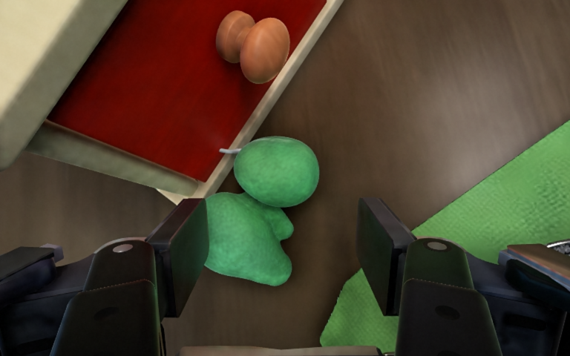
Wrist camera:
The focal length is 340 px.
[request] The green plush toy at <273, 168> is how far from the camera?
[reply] 136 mm
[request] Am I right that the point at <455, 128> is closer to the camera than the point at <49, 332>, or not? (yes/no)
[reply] No
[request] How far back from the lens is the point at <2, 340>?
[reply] 65 mm
